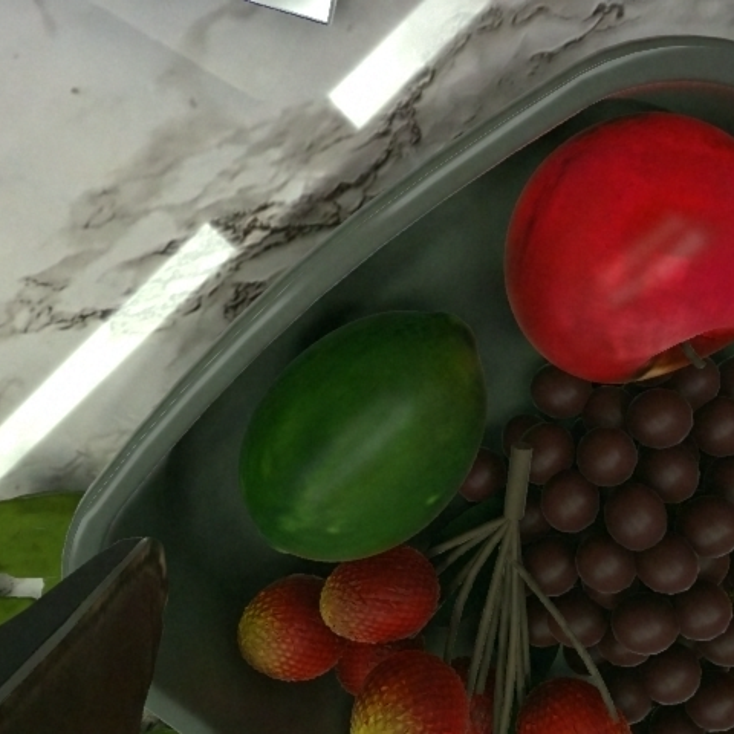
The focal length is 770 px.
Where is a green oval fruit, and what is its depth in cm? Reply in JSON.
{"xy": [375, 485], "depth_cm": 20.6}
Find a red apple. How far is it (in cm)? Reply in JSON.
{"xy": [587, 282], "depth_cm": 18.4}
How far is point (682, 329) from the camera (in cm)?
18.7
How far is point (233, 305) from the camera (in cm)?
25.0
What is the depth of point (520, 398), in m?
0.272
